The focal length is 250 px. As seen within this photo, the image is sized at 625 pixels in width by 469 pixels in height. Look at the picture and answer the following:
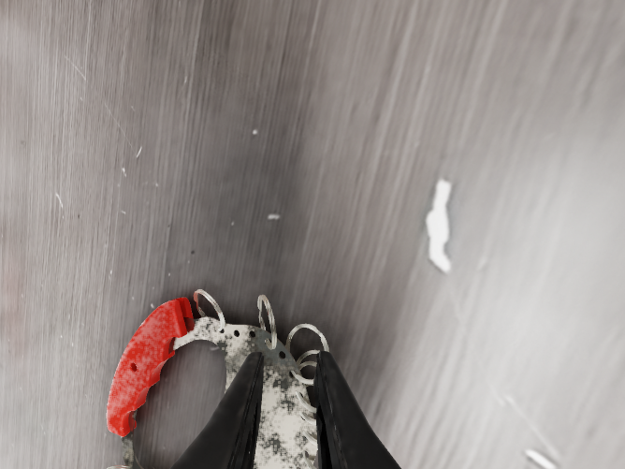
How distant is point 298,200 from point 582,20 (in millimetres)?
111

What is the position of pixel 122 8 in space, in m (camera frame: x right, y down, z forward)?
(-0.114, -0.135, 0.136)

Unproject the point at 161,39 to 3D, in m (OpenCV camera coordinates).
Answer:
(-0.085, -0.109, 0.130)

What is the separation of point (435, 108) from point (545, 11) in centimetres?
4.1

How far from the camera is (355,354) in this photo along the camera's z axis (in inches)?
4.66

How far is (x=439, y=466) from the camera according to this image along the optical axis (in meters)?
0.113

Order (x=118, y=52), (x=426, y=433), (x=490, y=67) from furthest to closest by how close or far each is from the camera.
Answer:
(x=118, y=52) > (x=426, y=433) > (x=490, y=67)

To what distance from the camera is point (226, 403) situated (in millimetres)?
67

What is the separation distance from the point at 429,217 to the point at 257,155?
8.2 cm

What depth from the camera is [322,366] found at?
8.5 centimetres

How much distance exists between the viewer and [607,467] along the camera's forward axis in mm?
96

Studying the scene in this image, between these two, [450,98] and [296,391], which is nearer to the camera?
[450,98]

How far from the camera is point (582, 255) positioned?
0.090 meters

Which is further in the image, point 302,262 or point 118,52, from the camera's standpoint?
point 118,52

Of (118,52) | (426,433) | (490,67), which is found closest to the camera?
(490,67)

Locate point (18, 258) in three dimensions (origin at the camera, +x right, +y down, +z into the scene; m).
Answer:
(-0.249, 0.020, 0.198)

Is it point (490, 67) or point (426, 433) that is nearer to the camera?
point (490, 67)

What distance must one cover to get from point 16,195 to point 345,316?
0.276 m

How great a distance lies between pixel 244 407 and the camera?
67mm

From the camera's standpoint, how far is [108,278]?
16.6 cm

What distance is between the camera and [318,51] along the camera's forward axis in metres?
0.106

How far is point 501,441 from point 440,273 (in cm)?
6.6

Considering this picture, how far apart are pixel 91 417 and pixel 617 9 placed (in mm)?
351
